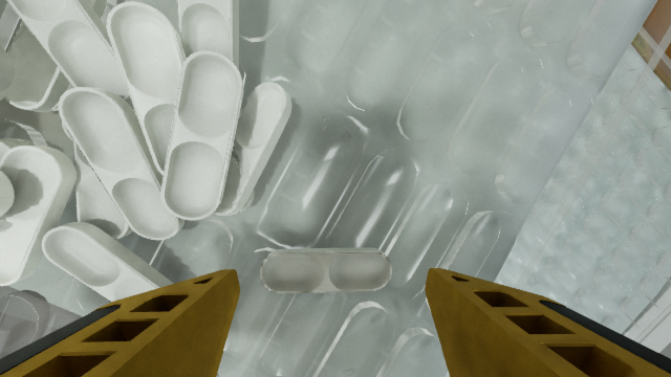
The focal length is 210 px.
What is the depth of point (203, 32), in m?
0.08
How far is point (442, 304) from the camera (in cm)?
7.8
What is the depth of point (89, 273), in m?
0.09
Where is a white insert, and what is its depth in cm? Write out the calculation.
Location: (296, 265)
Edge pixels: (259, 271), (392, 269)
Size in the image = √((392 - 259)² + (271 - 269)²) = 133 px
Real size ≈ 6.4 cm
Depth = focal length · real size / size in the image = 210 · 6.4 / 133 = 10.1 cm
